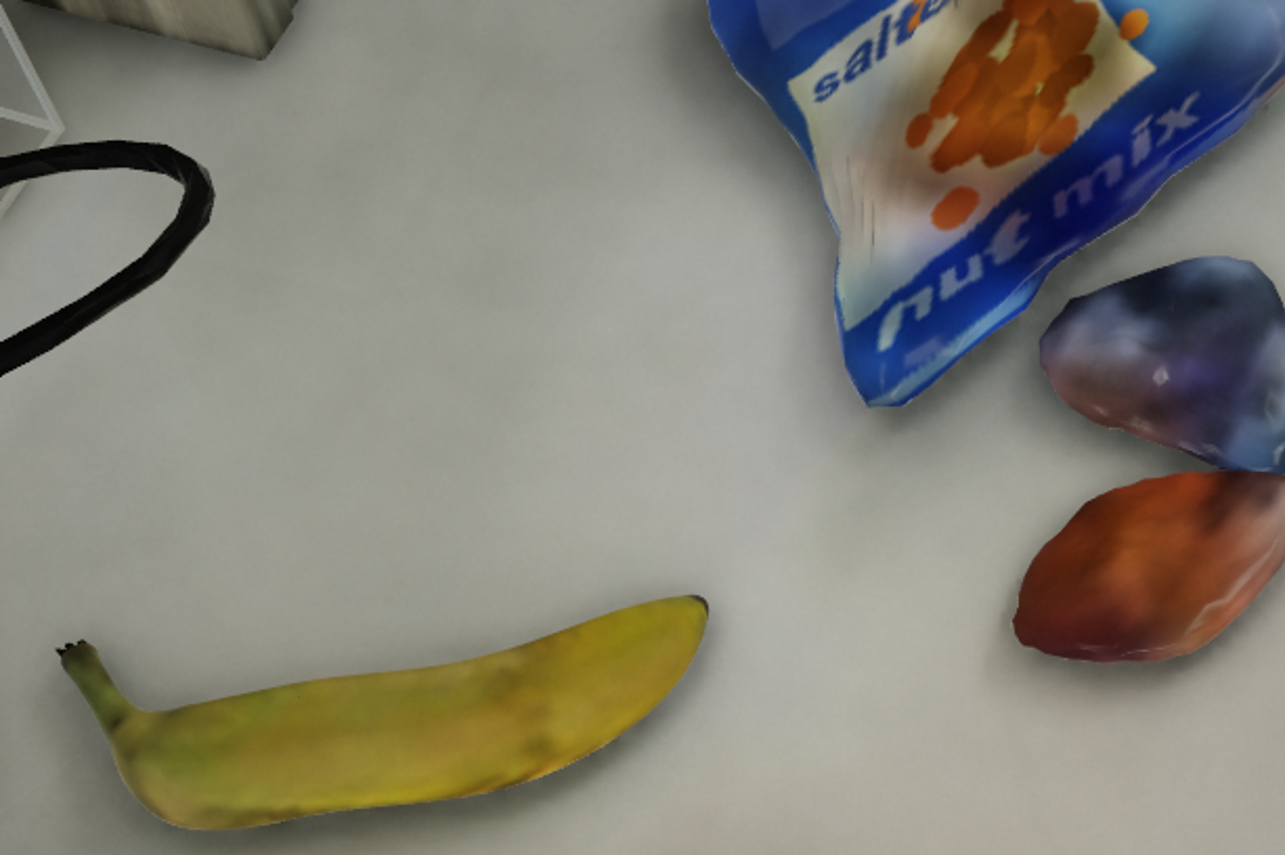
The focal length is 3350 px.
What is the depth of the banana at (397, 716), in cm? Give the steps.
Actual size ≈ 15.4 cm
Edges: (105, 738), (666, 697)
Size in the image = sqrt((666 - 105)^2 + (738 - 697)^2) = 562 px
Distance from the camera = focal length * actual size / size in the image = 3350 * 15.4 / 562 = 91.8 cm
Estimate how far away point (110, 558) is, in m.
0.979
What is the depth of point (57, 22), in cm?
111.3
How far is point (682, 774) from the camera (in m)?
0.905
